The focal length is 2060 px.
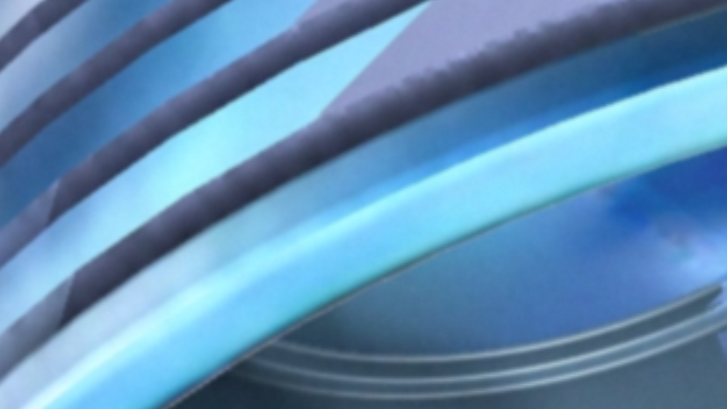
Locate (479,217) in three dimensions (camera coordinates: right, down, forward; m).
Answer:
(0.022, 0.002, 0.387)

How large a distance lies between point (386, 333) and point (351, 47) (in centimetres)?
42.2

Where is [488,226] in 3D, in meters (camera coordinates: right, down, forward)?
(0.023, 0.004, 0.390)

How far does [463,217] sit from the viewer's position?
38.6 cm

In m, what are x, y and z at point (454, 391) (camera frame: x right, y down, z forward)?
(0.036, 0.076, 0.839)

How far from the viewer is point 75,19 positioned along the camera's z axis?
0.445m

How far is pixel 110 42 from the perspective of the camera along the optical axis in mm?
436

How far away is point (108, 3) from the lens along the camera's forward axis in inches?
17.33

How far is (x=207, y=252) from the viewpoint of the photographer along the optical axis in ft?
1.283

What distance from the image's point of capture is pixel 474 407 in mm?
840

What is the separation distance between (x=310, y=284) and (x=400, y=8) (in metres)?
0.060

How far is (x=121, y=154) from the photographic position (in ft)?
1.400

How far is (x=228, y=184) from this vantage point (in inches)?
15.85

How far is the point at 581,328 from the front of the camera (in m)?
0.840

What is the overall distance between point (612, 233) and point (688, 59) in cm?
42.5
